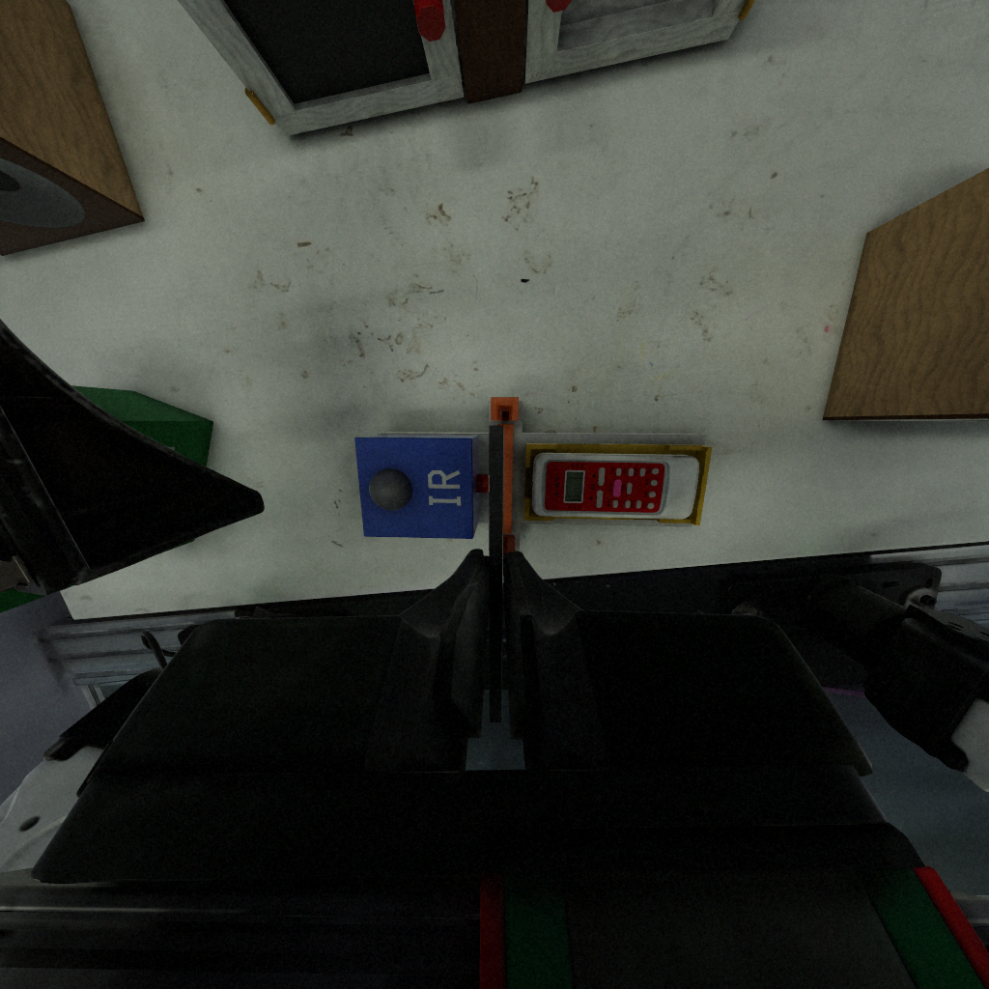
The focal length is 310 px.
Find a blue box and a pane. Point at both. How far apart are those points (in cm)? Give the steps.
Blue box: pixel (439, 468), depth ~ 23.7 cm
Pane: pixel (496, 491), depth ~ 11.3 cm
Difference across the image ~ 4.6 cm
Depth difference = 23.7 - 11.3 = 12.4 cm
Straight-line distance = sqrt(difference across the image**2 + depth difference**2) = sqrt(4.6**2 + 12.4**2) = 13.2 cm
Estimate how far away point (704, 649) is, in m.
0.030
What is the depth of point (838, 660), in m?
0.334
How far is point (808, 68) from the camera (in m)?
0.235
